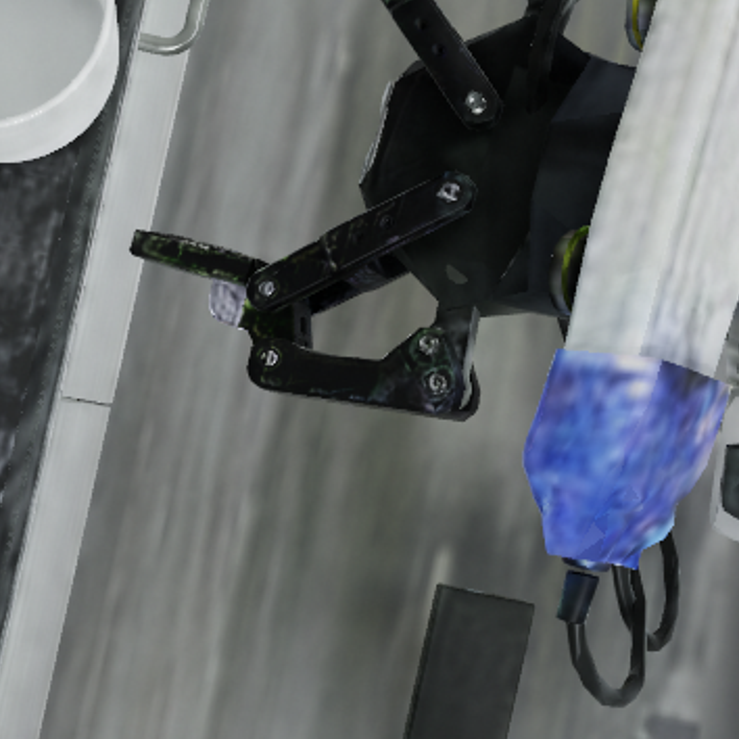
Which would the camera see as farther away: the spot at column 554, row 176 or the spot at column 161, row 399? The spot at column 161, row 399.
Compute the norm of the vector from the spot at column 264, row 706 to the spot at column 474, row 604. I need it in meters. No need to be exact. 0.2 m.
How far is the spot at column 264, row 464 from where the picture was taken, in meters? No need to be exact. 1.5 m.
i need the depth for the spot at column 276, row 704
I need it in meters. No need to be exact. 1.5 m.
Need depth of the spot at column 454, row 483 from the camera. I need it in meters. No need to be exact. 1.5 m.
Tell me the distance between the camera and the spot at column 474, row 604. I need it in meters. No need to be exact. 1.4 m.
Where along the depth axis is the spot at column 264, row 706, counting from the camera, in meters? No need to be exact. 1.5 m.
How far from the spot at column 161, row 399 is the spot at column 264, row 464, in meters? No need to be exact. 0.1 m.
